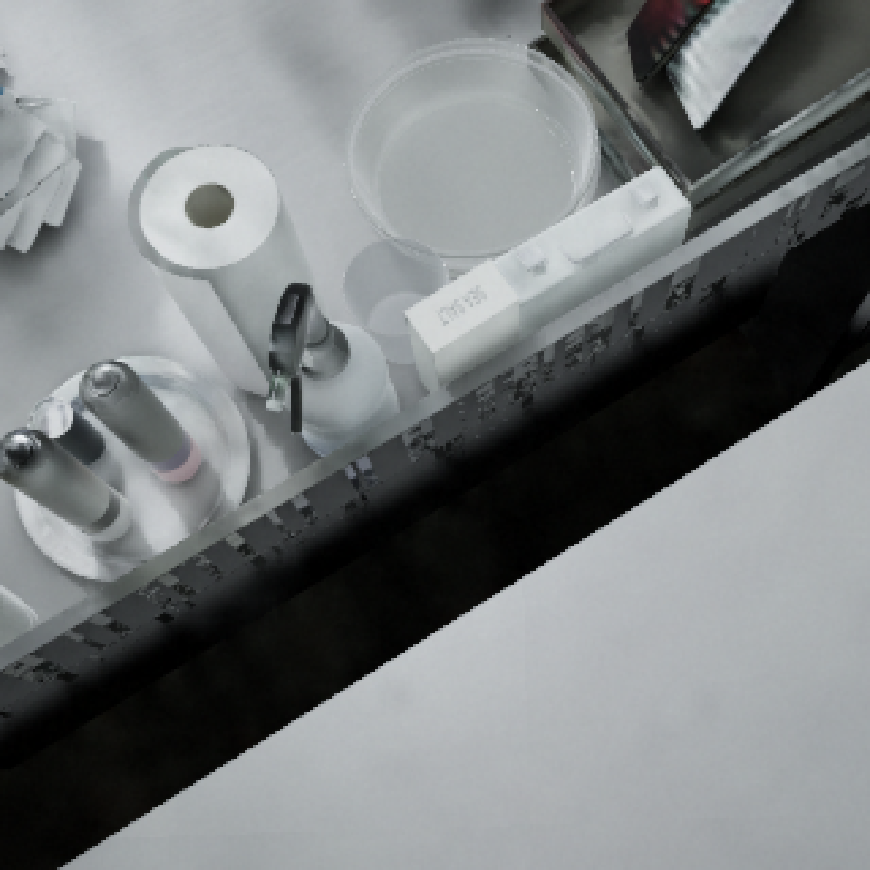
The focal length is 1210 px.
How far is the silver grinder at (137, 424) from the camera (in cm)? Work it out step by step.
True span ≈ 4.6 cm
Endpoints: (122, 440), (160, 402)
Span in pixels = √((160 - 122)² + (440 - 402)²) = 54 px
Depth = focal length × true span / span in pixels = 1210 × 4.6 / 54 = 103.1 cm
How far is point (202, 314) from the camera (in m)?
1.036
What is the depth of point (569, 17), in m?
1.302
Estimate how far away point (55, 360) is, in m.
1.239
